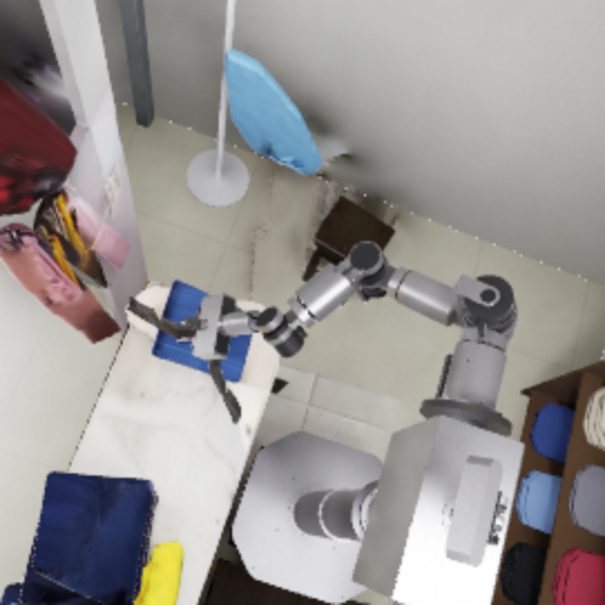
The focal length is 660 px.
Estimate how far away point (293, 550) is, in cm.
246.3
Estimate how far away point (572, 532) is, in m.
2.502
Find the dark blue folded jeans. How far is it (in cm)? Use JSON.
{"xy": [108, 554], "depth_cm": 131.9}
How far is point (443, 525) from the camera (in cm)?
110.5
